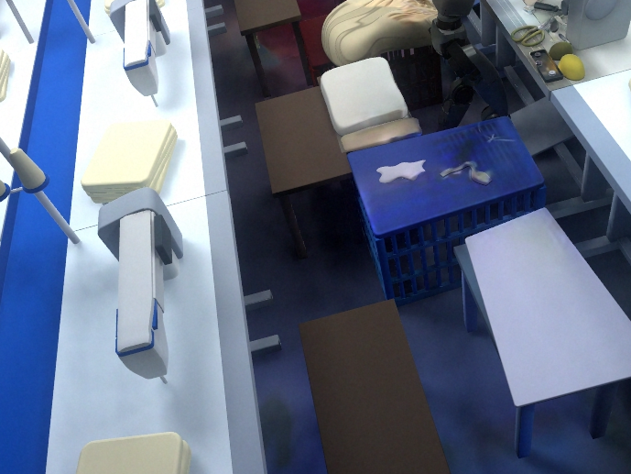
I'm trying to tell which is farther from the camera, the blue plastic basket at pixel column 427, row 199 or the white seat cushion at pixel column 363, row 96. The white seat cushion.
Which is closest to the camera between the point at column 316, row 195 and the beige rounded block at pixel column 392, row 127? The beige rounded block at pixel column 392, row 127.
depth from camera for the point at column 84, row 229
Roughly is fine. 2.2 m.
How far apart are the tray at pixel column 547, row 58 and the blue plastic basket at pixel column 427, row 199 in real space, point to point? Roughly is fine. 0.6 m.
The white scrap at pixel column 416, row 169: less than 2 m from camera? No.
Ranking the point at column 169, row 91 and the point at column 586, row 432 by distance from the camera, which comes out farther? The point at column 169, row 91.
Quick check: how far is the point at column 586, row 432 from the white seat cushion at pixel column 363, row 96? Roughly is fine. 1.5 m.
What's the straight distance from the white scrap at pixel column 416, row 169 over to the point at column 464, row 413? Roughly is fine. 0.9 m.
